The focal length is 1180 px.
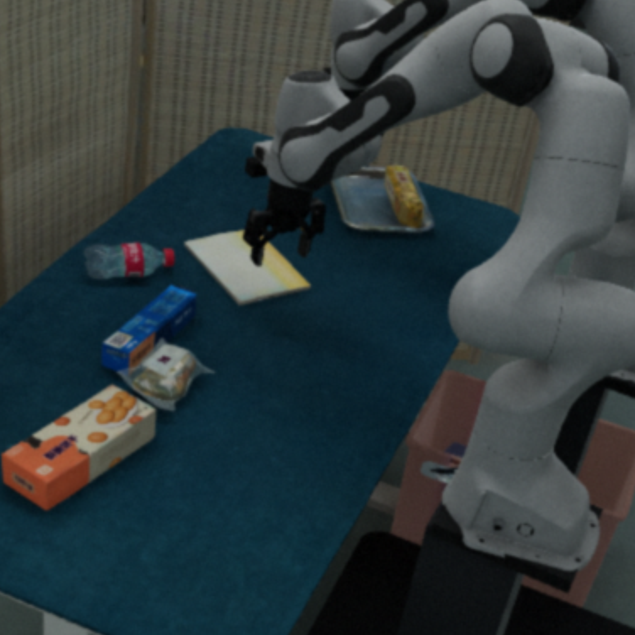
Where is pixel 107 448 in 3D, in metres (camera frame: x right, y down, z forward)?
(-0.297, 0.185, 1.650)

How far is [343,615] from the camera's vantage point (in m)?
2.31

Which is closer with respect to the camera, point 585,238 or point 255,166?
point 585,238

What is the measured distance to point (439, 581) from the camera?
172.1cm

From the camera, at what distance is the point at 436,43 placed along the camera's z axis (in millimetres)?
1642

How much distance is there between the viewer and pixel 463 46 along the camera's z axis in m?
1.61

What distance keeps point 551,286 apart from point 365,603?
1.08 meters

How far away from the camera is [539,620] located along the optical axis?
2.37 m

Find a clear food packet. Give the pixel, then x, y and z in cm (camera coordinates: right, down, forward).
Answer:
(157,380), at (-24.4, 9.7, 179.8)

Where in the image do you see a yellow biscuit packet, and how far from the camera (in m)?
[404, 206], 2.359 m

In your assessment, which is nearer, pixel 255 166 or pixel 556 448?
pixel 255 166

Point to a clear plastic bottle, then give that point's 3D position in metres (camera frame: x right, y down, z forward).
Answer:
[112, 257], at (-0.358, -0.105, 2.052)

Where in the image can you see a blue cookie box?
[147,333]

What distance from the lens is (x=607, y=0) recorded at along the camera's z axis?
5.854ft

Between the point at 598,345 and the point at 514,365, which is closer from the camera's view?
the point at 598,345

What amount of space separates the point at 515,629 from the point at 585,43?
4.141ft

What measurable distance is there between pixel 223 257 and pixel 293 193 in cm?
29.3

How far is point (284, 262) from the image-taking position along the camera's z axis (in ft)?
7.19

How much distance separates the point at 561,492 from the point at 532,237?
1.219ft

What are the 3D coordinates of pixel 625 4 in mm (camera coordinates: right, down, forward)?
(447, -455, 1774)

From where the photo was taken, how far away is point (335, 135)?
5.663 ft
